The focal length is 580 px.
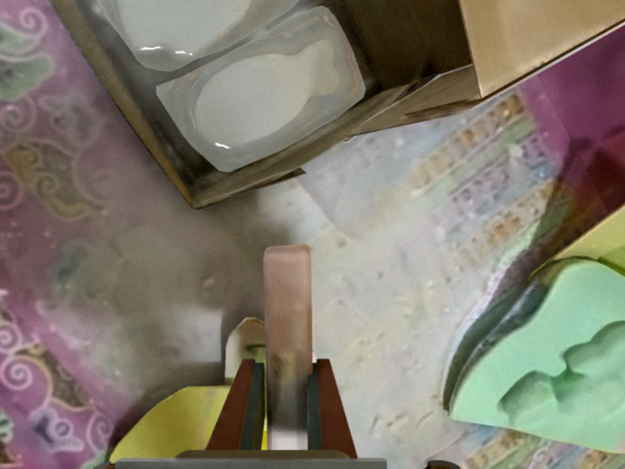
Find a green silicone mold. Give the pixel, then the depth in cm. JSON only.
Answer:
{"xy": [560, 355], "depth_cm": 28.4}

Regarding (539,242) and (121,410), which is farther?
(539,242)

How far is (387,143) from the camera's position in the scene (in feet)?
0.91

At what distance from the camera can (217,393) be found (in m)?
0.25

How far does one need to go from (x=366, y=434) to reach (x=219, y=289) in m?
0.11

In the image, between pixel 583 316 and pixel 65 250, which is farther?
pixel 583 316

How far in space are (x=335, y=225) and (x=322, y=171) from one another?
0.03m

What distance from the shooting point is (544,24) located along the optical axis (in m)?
0.13

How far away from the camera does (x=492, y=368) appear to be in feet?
0.92

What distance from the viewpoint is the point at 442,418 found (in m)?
0.30

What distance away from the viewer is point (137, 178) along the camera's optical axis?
9.93 inches

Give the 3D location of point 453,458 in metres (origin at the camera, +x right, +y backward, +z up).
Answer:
(0.074, -0.305, -0.118)

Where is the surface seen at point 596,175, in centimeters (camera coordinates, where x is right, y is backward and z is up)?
(14.7, -30.2, 3.1)

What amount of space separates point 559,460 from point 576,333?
0.09m

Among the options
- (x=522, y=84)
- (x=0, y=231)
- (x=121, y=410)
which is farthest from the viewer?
(x=522, y=84)

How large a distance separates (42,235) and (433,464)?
193 mm

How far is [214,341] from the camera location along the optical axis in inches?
10.56

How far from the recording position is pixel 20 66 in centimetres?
23.6
